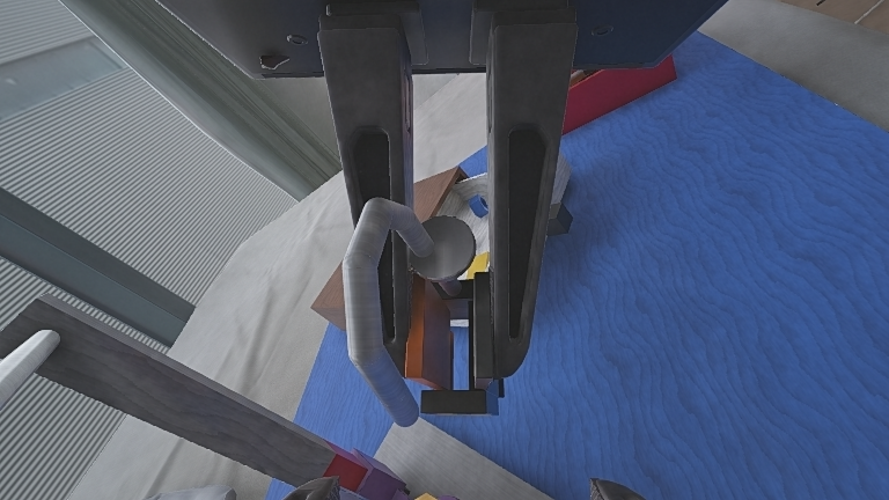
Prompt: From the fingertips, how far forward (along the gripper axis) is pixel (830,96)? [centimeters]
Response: Around 21.9 cm

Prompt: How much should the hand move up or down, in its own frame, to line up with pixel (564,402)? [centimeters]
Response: Down: 3.8 cm

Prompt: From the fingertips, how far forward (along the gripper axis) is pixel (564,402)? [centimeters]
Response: Around 15.4 cm

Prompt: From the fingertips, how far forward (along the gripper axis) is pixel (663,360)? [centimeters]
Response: Around 13.5 cm

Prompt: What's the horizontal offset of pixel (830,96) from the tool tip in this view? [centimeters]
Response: Right: 26.0 cm

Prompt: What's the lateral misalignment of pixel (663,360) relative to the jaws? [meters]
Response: Right: 0.104 m

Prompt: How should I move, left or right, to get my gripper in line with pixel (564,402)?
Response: Right

